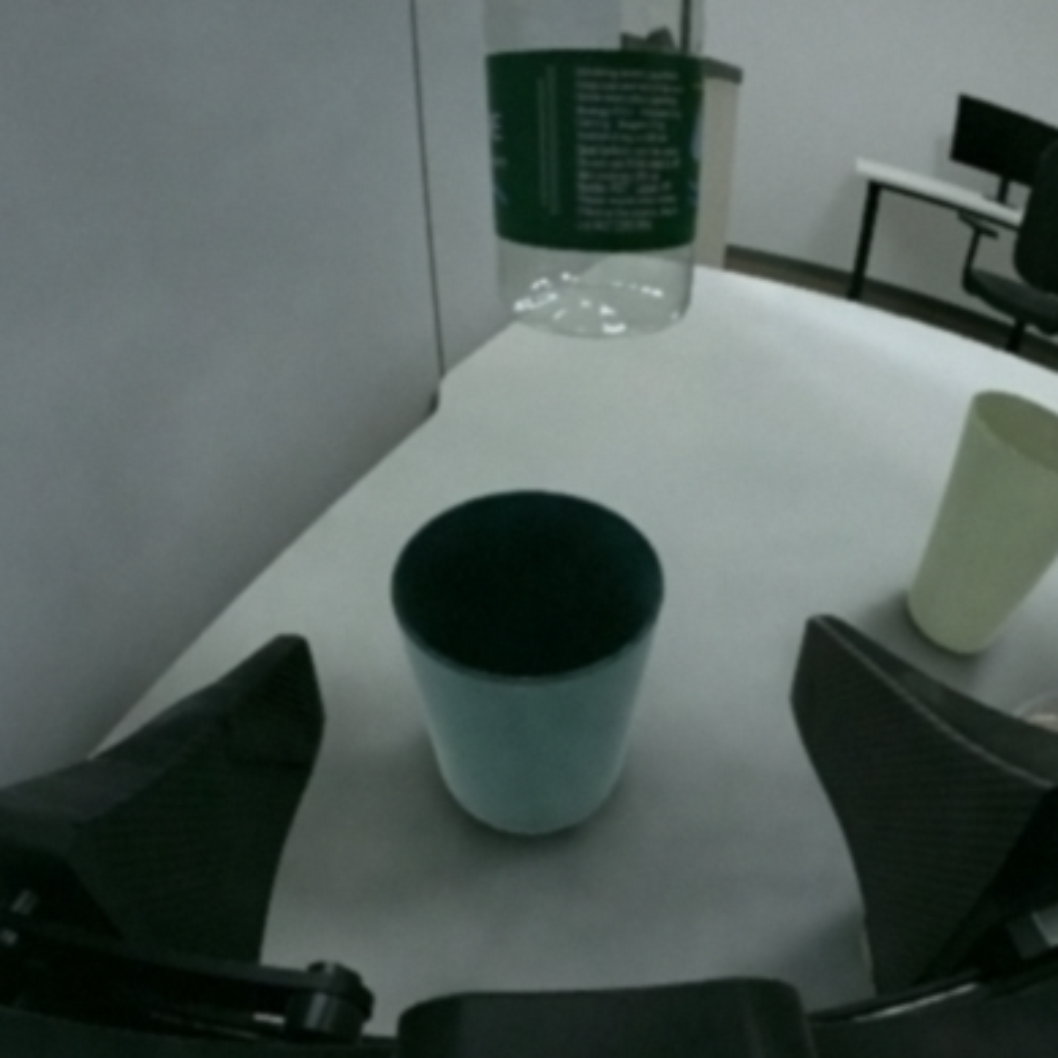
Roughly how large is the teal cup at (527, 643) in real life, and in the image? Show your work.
Actual size ≈ 11.0 cm
Endpoints: (527, 490), (527, 832)
Size in pixels = 832 − 490 = 342 px
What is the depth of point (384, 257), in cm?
36.0
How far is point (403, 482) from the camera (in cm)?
37.0
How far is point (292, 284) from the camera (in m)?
0.301
